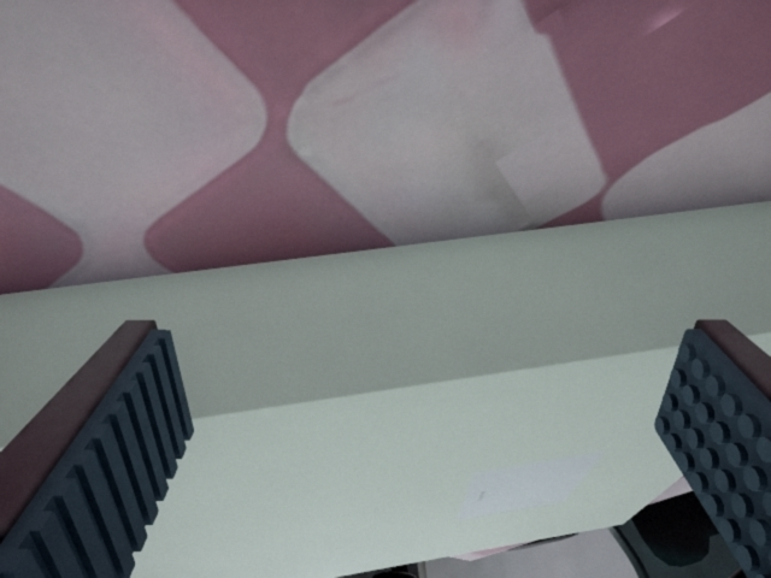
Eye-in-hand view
- The gripper needs to line up with pixel (211, 347); what side-to-side move does that take (centimetres)? Tell me briefly.
- Something like 6.0 cm to the left.
- Is 21 cm more than the distance from the fingertips to pixel (766, 272)?
- Yep.
- What's the sideways correction so the jaws line up with pixel (288, 326) (centimetres)? Tell me briefly.
- From here, 3.7 cm to the left.
